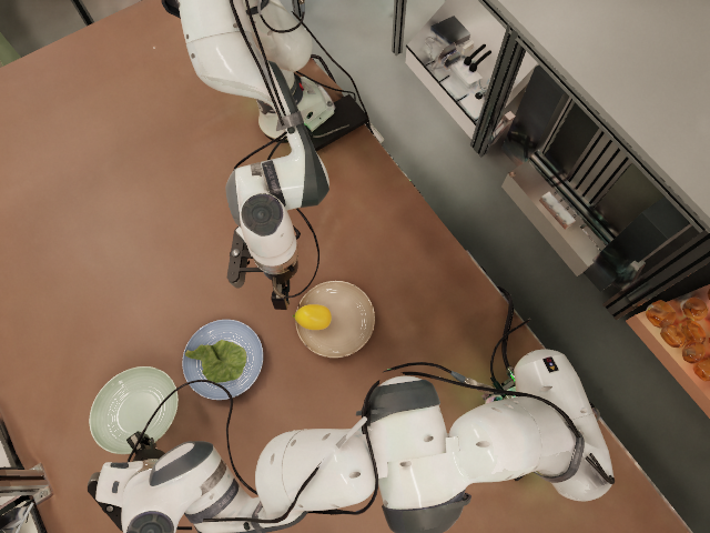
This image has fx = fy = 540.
Looking through the camera, the blue plate at [223, 327] is about 137cm away.
Of the yellow lemon at [318, 317] and pixel [436, 188], the more distant from the viewpoint is pixel [436, 188].
The blue plate at [223, 327] and the yellow lemon at [318, 317] sit about 25cm from each other.
The z-distance from the camera to the green lettuce at [217, 361] is 134cm.
The distance of pixel [540, 392] from pixel [436, 188] is about 155cm.
Looking through the camera, pixel [541, 199] is about 218cm away.
